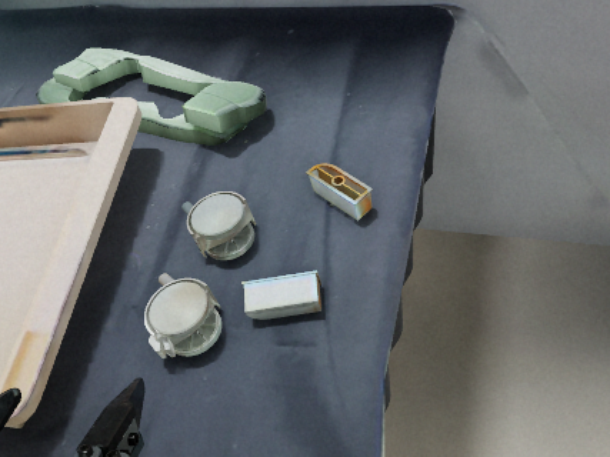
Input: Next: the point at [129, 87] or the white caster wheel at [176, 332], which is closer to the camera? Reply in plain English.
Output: The white caster wheel at [176, 332] is the nearer one.
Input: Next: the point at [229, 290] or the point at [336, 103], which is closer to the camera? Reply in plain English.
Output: The point at [229, 290] is the nearer one.
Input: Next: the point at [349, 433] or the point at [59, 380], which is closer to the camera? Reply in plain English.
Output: The point at [349, 433] is the nearer one.
